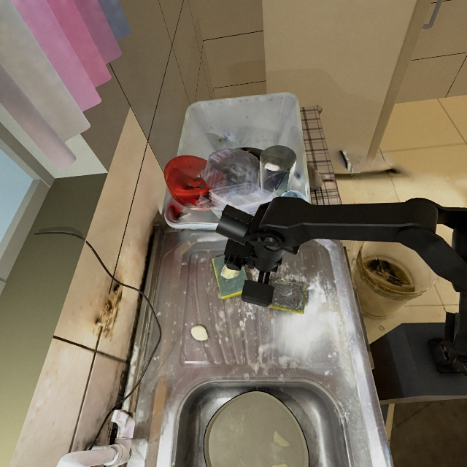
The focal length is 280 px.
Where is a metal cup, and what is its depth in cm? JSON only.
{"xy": [279, 157], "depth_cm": 79.1}
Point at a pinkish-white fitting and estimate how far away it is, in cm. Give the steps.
Position in the image: (129, 419)
Edge pixels: (115, 423), (134, 425)
Apparent span = sqrt((134 - 115)^2 + (425 - 423)^2) = 19 px
Actual span ≈ 3.3 cm
Distance from the camera = focal length * actual span / apparent span = 280 * 3.3 / 19 = 48.6 cm
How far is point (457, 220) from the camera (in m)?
0.35
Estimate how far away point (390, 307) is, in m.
1.23
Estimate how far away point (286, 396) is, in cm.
69.1
